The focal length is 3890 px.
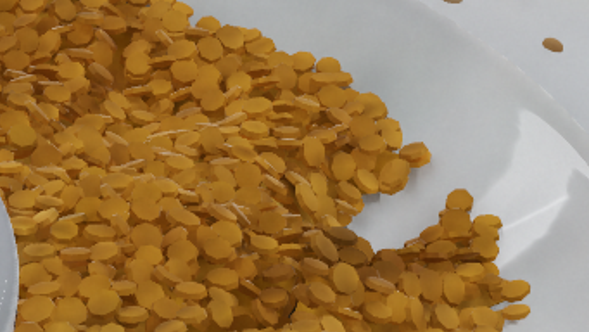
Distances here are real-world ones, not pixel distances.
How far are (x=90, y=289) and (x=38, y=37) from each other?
0.250 feet

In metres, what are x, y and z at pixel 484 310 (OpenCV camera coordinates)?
(0.024, 0.019, 0.500)

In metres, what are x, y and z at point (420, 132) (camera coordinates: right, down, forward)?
(0.017, -0.005, 0.536)

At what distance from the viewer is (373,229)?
1.720 feet

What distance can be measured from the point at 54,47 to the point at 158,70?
1.5cm

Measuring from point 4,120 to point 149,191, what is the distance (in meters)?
0.031

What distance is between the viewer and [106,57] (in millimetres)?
544

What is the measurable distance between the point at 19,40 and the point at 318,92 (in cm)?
4.2

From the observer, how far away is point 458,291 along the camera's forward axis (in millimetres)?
501

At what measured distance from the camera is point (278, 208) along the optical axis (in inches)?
20.07

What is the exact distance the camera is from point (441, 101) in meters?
0.538

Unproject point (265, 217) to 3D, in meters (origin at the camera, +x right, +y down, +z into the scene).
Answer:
(-0.004, 0.007, 0.501)

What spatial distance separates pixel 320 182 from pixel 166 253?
0.141 feet

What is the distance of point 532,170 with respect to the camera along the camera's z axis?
0.523 metres

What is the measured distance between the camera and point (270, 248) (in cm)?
49.0

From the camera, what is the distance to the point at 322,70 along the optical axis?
54.7 centimetres

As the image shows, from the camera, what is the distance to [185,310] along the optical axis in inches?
18.65
